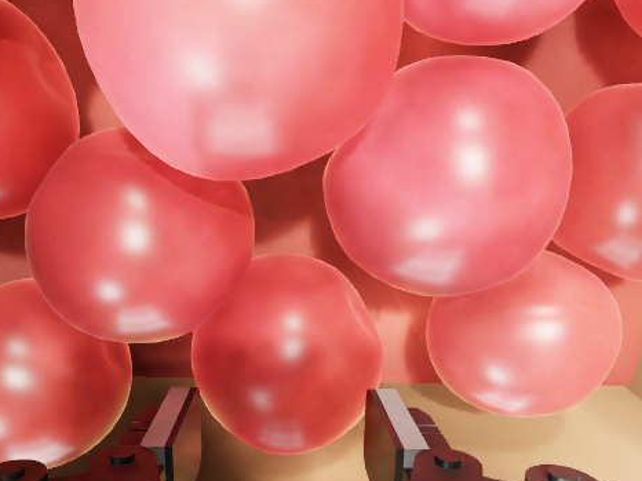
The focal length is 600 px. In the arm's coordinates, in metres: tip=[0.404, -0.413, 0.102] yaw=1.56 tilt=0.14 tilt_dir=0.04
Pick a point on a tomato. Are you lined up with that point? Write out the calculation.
Tomato: at (305, 345)
Spot straight below the gripper: (282, 391)
Gap right in the image ≈ 0.006 m
Gap up in the image ≈ 0.012 m
Image right, in the arm's axes = (cos(yaw), sin(yaw)) = (cos(1.56), sin(1.56)) = (0.011, 1.000)
Image up, in the arm's axes = (-sin(yaw), cos(yaw)) = (-1.000, 0.011)
Move = gap right × image right + gap up × image up = 0.006 × (0.011, 1.000) + 0.012 × (-1.000, 0.011) = (-0.012, 0.006) m
Target = tip + move = (0.404, -0.413) + (-0.012, 0.006) = (0.392, -0.407) m
Distance to move = √((-0.012)² + 0.006²) = 0.013 m
Lined up (within 0.02 m)? 0.013 < 0.02, so yes
